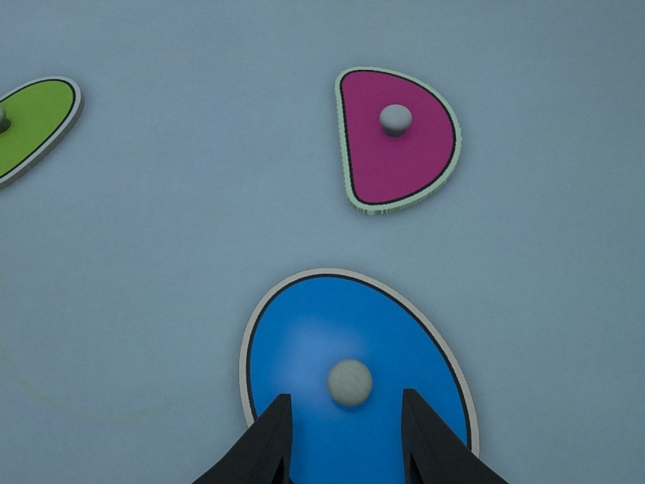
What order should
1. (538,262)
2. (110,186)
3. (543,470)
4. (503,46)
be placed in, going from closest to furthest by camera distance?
(543,470)
(538,262)
(110,186)
(503,46)

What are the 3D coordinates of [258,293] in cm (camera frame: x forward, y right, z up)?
(14.6, -2.3, -1.8)

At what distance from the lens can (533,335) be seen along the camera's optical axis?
5.24 inches

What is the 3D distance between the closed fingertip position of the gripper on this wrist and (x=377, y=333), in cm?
3.3

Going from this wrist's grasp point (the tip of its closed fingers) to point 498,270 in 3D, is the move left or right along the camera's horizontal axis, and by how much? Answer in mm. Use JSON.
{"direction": "right", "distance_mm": 58}

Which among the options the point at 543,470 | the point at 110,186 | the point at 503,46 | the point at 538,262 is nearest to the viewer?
the point at 543,470

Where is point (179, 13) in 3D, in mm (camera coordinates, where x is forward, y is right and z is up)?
(226, -79, 126)

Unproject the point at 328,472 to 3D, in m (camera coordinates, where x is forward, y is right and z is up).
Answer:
(0.116, 0.002, -0.066)

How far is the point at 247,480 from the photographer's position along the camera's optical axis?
67mm

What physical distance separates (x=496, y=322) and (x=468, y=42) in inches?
5.74

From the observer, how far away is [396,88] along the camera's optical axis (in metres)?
0.186

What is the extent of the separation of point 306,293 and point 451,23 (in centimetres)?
16.6

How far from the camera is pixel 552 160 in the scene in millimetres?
166

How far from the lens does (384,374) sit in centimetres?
12.7

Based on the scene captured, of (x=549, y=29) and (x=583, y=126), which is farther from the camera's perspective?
(x=549, y=29)

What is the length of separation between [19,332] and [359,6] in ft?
0.713

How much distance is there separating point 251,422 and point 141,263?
0.239ft

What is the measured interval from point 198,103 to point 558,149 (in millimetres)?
163

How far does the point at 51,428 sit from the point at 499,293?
15.3 cm

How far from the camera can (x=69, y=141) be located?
185mm

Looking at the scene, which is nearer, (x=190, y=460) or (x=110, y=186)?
(x=190, y=460)

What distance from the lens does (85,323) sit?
144 millimetres

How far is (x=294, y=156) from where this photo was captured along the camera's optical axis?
17.4 centimetres

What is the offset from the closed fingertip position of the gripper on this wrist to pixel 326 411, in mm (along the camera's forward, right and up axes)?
(17, -5, -7)

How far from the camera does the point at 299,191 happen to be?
6.52 inches

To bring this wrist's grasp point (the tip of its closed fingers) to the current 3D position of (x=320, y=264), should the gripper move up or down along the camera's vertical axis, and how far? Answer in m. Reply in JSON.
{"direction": "up", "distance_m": 0.036}

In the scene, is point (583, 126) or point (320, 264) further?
point (583, 126)
